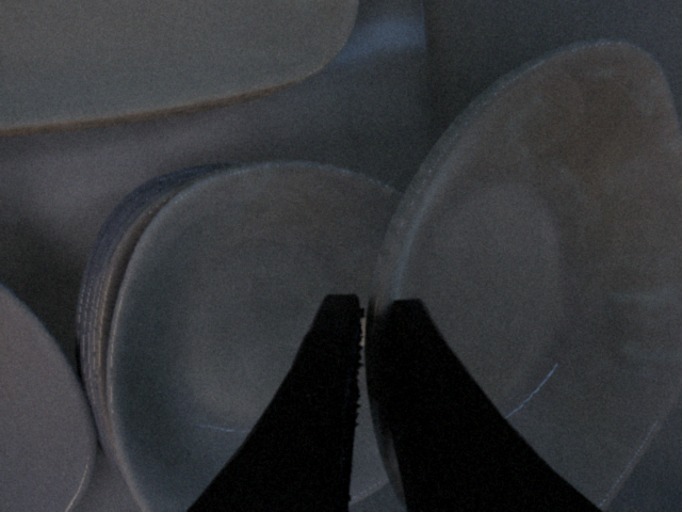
[request] How far is the point at <465, 409> from where the picture was taken? Reply in plain English.
[reply] Estimated at 8.3 cm.
[request] The point at <363, 64> is how far from the point at <294, 224>? Reply in plain English.
[reply] They're about 10.9 cm apart.
[request] Say whether the point at <363, 64> sits closer to the lens than the point at <286, 287> does.
[reply] No.
[request] I'd like the distance from the camera to the point at <261, 25>. Reply in plain English.
[reply] Estimated at 21.8 cm.
[request] Looking at this photo, what's the depth of the point at <294, 224>? Reply in plain English.
[reply] It's about 22.6 cm away.
